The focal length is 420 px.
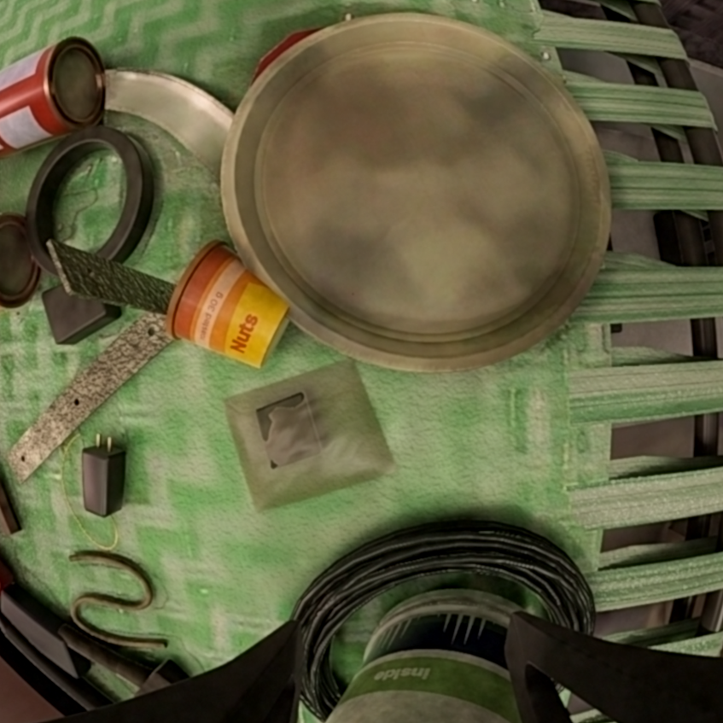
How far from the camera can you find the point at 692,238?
9.35 inches

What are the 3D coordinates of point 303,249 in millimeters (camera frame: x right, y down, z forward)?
(-31, -59, 216)

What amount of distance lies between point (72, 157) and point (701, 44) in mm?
1341

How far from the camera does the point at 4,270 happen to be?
0.699 feet

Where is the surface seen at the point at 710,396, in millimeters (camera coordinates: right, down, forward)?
(221, 25, 202)

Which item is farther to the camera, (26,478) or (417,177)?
(26,478)

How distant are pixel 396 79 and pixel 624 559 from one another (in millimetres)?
339

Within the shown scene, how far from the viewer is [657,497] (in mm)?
210

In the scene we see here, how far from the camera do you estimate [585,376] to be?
0.222 meters

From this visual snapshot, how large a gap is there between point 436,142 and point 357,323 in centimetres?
11.5

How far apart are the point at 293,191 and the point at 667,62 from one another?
0.998 feet

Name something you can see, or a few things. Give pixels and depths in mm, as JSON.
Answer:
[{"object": "small black plug", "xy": [98, 491], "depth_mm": 222}, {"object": "small translucent packet", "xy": [287, 462], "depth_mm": 225}, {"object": "round tray", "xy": [490, 195], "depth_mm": 218}, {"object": "black wire coil", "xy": [352, 572], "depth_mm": 213}, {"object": "dark grey ring clamp", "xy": [38, 199], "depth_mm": 225}]

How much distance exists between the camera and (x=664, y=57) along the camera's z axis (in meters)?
0.204

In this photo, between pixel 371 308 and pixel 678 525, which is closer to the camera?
pixel 371 308

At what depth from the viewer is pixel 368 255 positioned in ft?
0.711

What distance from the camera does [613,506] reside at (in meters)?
0.218

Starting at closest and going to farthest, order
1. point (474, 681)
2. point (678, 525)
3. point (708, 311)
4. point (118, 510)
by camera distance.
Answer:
point (474, 681) → point (708, 311) → point (118, 510) → point (678, 525)

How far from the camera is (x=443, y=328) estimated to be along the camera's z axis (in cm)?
21.9
